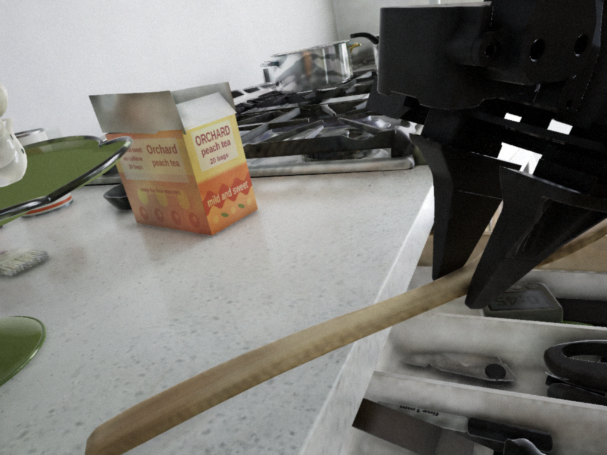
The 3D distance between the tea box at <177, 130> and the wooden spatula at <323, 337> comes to 11.0 inches.
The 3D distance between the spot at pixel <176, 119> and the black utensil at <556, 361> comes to 14.9 inches.
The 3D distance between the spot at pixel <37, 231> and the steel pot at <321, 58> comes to 28.9 inches.
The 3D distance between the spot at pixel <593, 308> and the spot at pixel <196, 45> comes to 39.9 inches.
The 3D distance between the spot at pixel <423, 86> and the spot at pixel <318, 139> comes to 16.5 inches.
